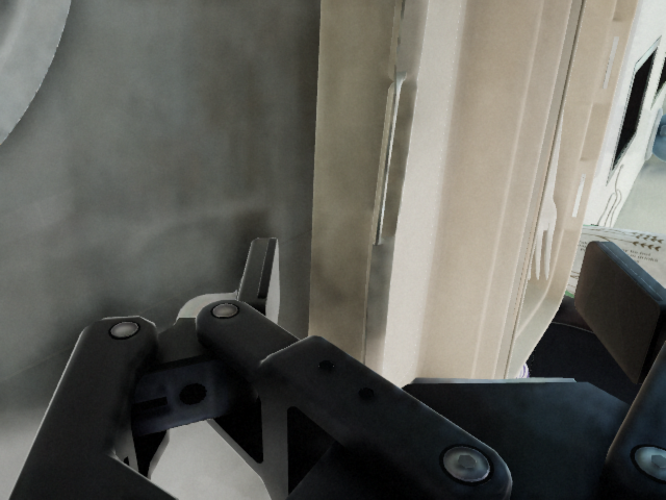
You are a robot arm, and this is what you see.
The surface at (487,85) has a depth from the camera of 9in.
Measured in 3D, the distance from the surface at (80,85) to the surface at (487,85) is 6in.
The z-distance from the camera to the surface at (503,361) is 11in.
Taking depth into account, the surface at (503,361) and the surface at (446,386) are 7in apart.
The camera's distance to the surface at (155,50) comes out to 4in.
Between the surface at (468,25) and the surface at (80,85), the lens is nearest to the surface at (80,85).
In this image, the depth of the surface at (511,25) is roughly 8in.
